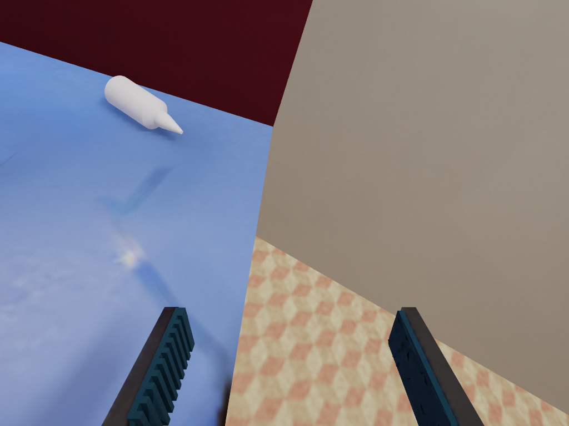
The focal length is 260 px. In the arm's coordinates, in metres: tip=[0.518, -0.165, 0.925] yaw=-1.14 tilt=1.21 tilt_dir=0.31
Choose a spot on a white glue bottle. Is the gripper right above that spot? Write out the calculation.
White glue bottle: pixel (150, 111)
Going straight down, the gripper lands at: (196, 412)
Error right in the picture: about -0.128 m
Error up in the picture: about 0.222 m
Picture right, in the arm's axes = (cos(yaw), sin(yaw)) = (cos(-1.14), sin(-1.14)) = (0.418, -0.909)
Picture up, in the arm's axes = (-sin(yaw), cos(yaw)) = (0.909, 0.418)
Move = error right * picture right + error up * picture up = -0.128 * (0.418, -0.909) + 0.222 * (0.909, 0.418) = (0.148, 0.209) m
Goal = tip + move = (0.518, -0.165) + (0.148, 0.209) = (0.666, 0.044) m
Distance to move = sqrt(0.148^2 + 0.209^2) = 0.256 m
Lined up (within 0.02 m)? 0.256 >= 0.02, so no
